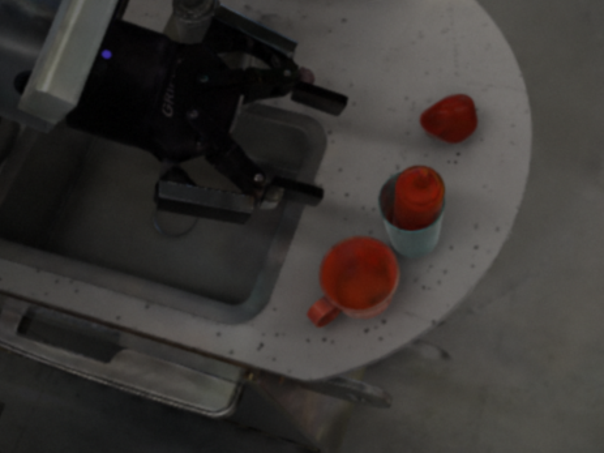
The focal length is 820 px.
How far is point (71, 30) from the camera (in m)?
0.417
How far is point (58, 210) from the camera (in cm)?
73.3
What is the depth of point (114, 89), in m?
0.485
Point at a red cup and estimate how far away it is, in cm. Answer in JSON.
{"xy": [355, 286], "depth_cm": 62.4}
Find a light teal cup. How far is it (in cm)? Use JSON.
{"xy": [407, 240], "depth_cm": 59.3}
